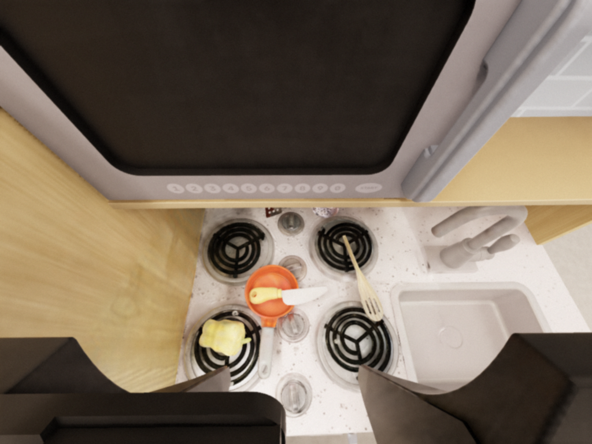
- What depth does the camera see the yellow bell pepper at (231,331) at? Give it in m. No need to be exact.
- 0.34 m
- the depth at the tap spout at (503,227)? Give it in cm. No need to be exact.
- 34 cm
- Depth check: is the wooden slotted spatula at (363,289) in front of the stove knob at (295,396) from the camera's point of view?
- no
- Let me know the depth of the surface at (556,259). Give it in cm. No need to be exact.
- 114 cm
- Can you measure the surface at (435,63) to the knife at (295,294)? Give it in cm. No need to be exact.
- 34 cm
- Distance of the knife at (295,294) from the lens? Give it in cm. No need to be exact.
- 40 cm
